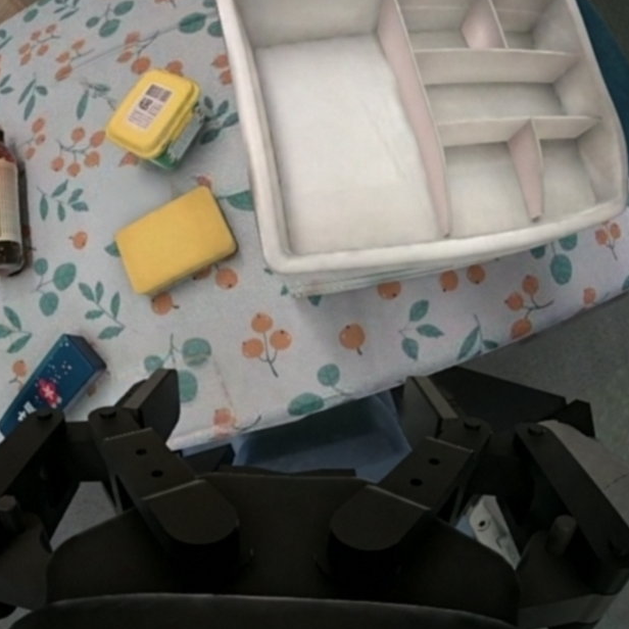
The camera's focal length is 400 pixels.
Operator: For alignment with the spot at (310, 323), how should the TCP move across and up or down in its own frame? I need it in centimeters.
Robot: In the gripper's own frame, pointing the fingers straight at the spot at (310, 323) calls for a shift of 1.6 centimeters to the right and 3.6 centimeters down.
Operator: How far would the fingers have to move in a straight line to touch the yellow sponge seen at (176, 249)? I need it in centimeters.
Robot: 26.1 centimeters from the fingertips.
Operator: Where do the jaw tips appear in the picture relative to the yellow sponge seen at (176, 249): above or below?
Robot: The jaw tips appear below the yellow sponge seen at (176, 249) in the picture.
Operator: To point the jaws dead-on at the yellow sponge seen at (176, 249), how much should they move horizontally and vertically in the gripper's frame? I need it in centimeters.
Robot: Go 11.5 centimeters to the left and 3.8 centimeters up.
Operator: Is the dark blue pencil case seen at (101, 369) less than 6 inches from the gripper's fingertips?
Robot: No
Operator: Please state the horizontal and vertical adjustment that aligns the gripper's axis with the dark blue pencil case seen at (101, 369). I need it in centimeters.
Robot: The sideways and vertical offset from the gripper's axis to the dark blue pencil case seen at (101, 369) is 20.4 centimeters to the left and 8.4 centimeters down.
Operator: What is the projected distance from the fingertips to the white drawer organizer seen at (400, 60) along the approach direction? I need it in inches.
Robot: About 2.6 inches, forward only.
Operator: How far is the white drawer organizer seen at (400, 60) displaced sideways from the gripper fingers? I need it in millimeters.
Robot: 59 millimeters to the right, roughly.
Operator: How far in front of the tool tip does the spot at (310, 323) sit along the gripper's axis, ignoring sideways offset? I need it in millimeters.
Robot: 241 millimeters ahead.
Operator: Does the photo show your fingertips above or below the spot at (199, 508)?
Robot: The fingertips appear above the spot at (199, 508) in the photo.
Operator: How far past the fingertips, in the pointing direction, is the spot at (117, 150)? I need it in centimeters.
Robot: It's 29.6 centimeters.
